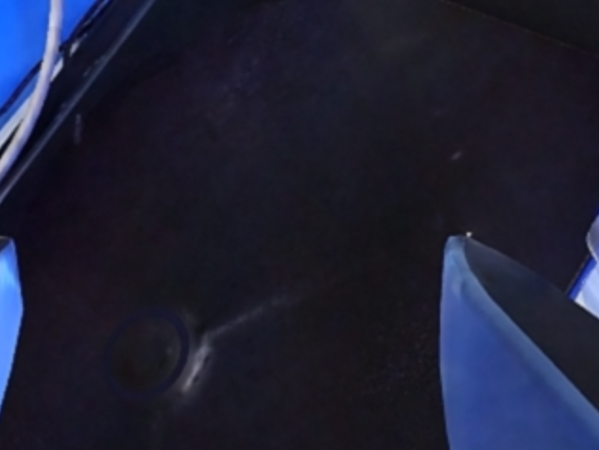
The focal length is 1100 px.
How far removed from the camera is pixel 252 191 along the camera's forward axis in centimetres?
42.3

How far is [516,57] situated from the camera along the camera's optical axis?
404mm

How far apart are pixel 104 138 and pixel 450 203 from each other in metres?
0.157

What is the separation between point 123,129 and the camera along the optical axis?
1.516 ft

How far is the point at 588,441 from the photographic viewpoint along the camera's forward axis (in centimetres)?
7.4

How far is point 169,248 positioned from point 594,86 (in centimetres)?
17.1

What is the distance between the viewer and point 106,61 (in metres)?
0.483

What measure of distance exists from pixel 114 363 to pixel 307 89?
12.9cm

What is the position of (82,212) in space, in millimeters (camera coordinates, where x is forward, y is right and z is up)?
(451, -88, 5)

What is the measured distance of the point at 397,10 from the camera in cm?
43.5

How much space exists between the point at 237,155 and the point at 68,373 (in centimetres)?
10.4

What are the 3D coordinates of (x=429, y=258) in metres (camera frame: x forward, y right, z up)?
(0.383, 0.046, -0.012)

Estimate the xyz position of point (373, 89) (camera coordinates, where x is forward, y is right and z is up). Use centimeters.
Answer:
(42.3, 2.9, 5.2)

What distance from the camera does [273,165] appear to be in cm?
42.5

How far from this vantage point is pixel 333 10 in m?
0.447

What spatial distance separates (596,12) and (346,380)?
0.578 feet

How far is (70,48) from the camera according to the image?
0.534 m
